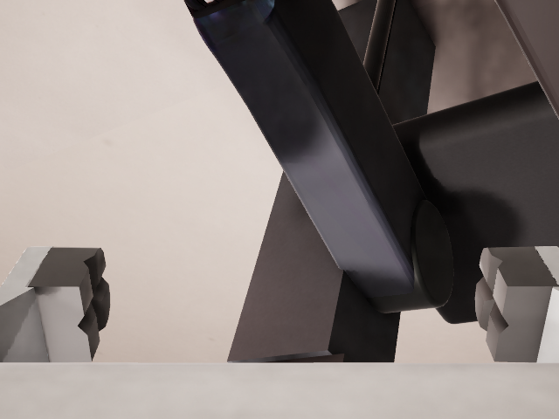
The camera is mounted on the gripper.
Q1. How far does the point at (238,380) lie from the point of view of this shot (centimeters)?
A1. 9.0

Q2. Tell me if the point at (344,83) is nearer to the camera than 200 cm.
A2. yes

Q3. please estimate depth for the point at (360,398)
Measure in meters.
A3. 0.087

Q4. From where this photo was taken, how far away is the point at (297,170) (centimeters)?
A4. 70.1

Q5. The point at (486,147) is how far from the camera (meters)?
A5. 0.776

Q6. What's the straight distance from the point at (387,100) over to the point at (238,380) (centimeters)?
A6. 94.0

